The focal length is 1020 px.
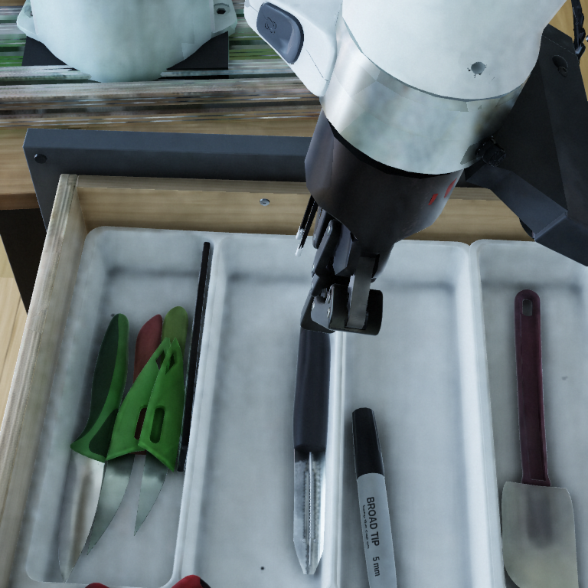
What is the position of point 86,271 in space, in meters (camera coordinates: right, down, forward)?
(-0.150, -0.016, 0.741)

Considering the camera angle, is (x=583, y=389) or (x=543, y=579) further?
(x=583, y=389)

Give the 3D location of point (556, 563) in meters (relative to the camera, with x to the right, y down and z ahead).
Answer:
(0.166, 0.169, 0.644)

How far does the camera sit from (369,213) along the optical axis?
1.598 ft

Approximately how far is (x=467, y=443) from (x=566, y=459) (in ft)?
0.231

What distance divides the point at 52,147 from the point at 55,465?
0.737ft

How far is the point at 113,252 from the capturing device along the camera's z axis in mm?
780

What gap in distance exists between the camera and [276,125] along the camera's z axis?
2.855 ft

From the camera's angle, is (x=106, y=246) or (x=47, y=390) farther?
(x=106, y=246)

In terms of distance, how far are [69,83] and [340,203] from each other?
43.8cm

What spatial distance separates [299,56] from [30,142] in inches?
12.74

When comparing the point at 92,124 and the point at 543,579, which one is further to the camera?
the point at 92,124

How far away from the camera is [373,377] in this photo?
73.8 cm

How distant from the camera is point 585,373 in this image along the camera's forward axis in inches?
29.18

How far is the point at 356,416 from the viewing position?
70.1 cm

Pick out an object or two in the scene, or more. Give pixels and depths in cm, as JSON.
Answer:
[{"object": "red handled paring knife", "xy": [109, 507], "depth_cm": 67.3}, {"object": "dark red handled spatula", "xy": [544, 527], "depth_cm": 65.7}, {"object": "marker", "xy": [367, 500], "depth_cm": 66.2}, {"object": "green handled paring knife", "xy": [151, 471], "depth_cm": 68.9}, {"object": "black handled utensil", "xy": [315, 343], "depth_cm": 72.6}, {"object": "green knife cover", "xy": [142, 389], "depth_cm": 72.0}]

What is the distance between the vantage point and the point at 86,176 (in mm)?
743

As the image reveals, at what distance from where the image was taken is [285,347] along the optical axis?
0.752 m
